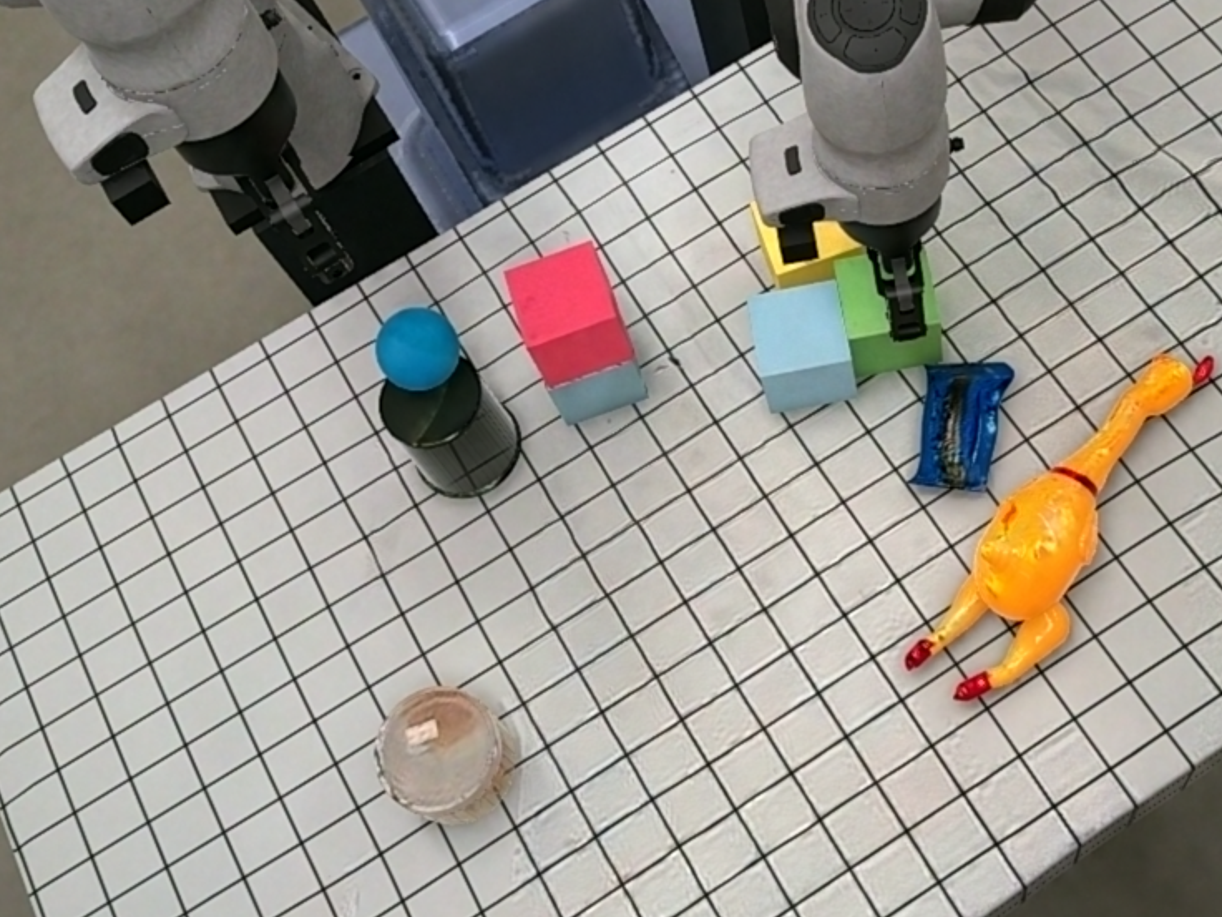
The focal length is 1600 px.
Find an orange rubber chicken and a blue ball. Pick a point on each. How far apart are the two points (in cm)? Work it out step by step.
Orange rubber chicken: at (1015, 560), depth ≈ 111.3 cm
Blue ball: at (417, 346), depth ≈ 116.2 cm
Offset in the image plane ≈ 45.1 cm
Depth offset = 116.2 − 111.3 = 4.9 cm
Distance = √(offset in the image plane² + depth offset²) = √(45.1² + 4.9²) = 45.4 cm
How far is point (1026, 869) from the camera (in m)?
1.09
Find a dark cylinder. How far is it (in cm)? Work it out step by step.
Position in the image: (450, 452)
Opposite edges: (408, 456), (494, 395)
Apparent size = √((494 − 408)² + (456 − 395)²) = 105 px
Real size ≈ 8.0 cm
Depth = focal length × real size ÷ apparent size = 1600 × 8.0 ÷ 105 = 121.9 cm
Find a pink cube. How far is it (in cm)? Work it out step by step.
Position in the image: (571, 333)
Opposite edges: (546, 255), (589, 375)
Apparent size = √((589 − 546)² + (375 − 255)²) = 127 px
Real size ≈ 9.8 cm
Depth = focal length × real size ÷ apparent size = 1600 × 9.8 ÷ 127 = 123.5 cm
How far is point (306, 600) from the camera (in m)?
1.26
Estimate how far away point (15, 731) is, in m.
1.26
